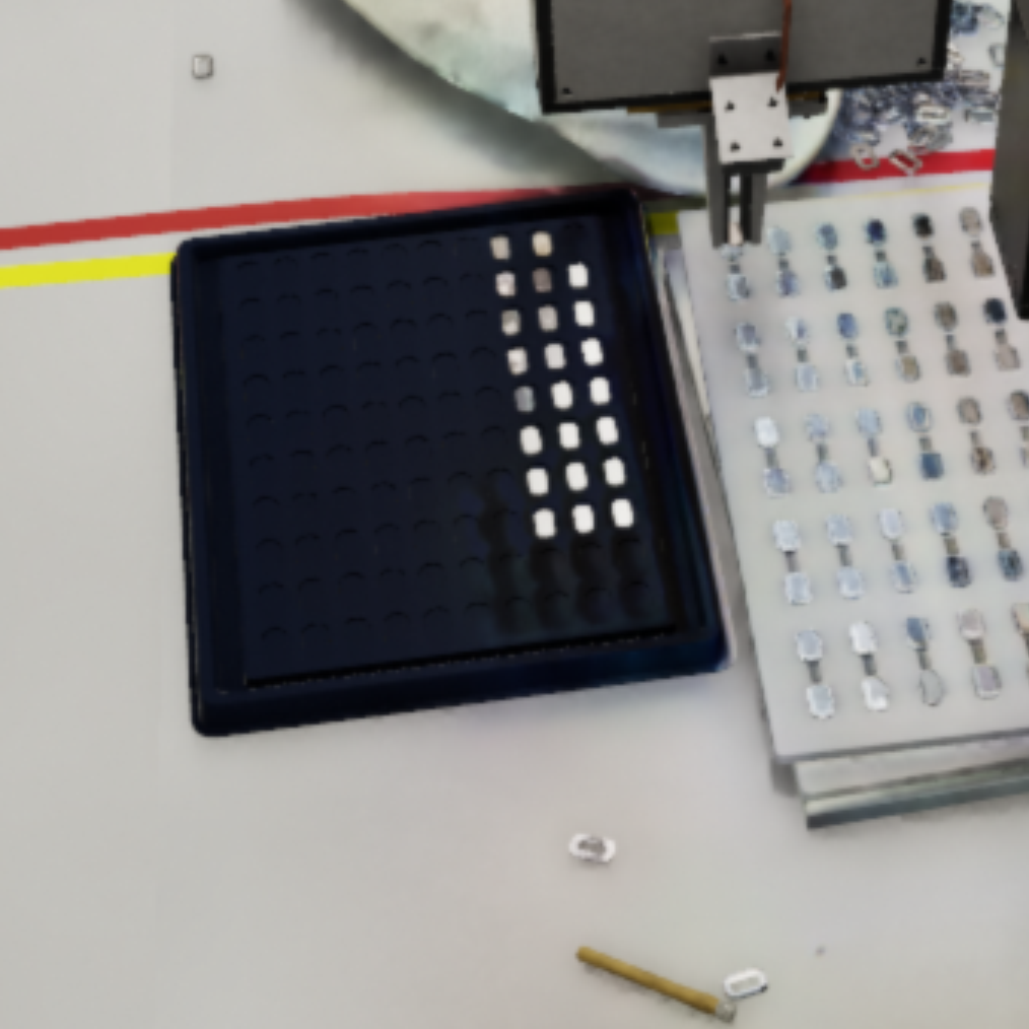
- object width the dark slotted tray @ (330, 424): 8.0 inches
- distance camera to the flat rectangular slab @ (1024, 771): 39.4 inches
